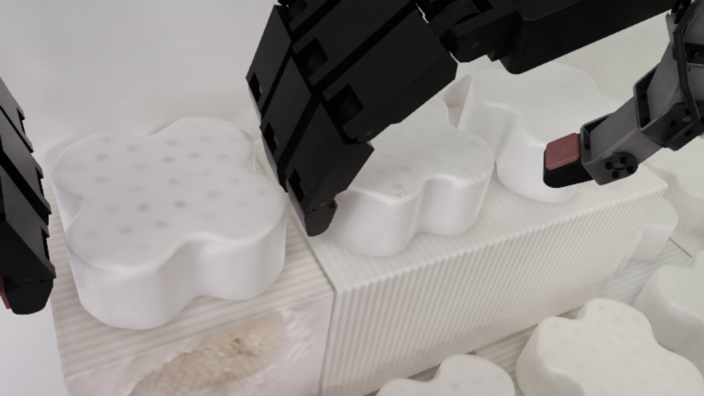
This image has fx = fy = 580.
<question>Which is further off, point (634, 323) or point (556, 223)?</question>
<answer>point (634, 323)</answer>
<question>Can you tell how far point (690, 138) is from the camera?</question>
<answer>29.8 cm</answer>
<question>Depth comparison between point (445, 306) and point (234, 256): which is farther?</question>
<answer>point (445, 306)</answer>
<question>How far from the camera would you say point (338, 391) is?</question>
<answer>43.9 cm</answer>
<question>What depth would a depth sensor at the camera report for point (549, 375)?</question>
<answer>45.7 cm</answer>
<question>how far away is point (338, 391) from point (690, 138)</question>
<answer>29.0 cm</answer>
